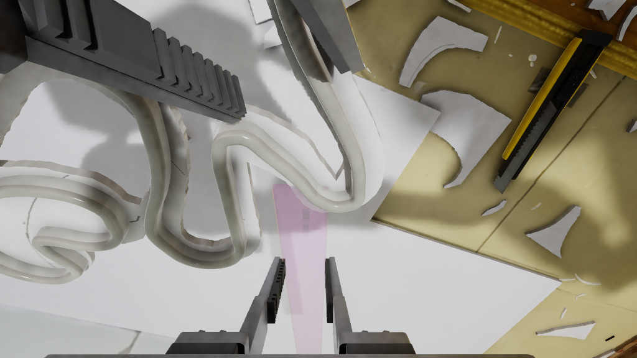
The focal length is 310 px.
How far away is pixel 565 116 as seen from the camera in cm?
31.9

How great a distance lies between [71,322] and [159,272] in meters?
0.195

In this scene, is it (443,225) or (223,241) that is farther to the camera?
(443,225)

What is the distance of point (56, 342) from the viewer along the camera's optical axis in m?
0.455

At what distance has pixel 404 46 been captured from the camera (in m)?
0.285

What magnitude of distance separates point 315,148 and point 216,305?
1.383 ft

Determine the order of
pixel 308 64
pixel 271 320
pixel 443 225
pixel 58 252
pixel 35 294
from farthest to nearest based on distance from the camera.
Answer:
pixel 35 294, pixel 443 225, pixel 58 252, pixel 271 320, pixel 308 64

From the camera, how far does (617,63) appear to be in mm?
290

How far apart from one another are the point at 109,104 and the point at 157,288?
27.6cm

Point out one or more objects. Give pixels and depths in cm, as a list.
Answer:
- white curved foam scrap (432, 38): 27.7 cm
- white foam triangular scrap (551, 237): 39.7 cm
- yellow utility knife (570, 82): 28.4 cm

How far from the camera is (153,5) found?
0.263 m

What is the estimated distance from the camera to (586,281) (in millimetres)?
444

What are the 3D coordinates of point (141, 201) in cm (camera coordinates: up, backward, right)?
(-1.2, -16.1, -9.3)

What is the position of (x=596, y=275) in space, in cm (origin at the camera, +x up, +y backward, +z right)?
(-13.7, -44.0, 39.8)

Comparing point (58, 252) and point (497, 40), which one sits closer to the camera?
point (58, 252)

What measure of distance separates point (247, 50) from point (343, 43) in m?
0.240

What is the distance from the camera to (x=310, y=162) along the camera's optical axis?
0.461 feet

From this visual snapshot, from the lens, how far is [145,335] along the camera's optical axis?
0.503 meters
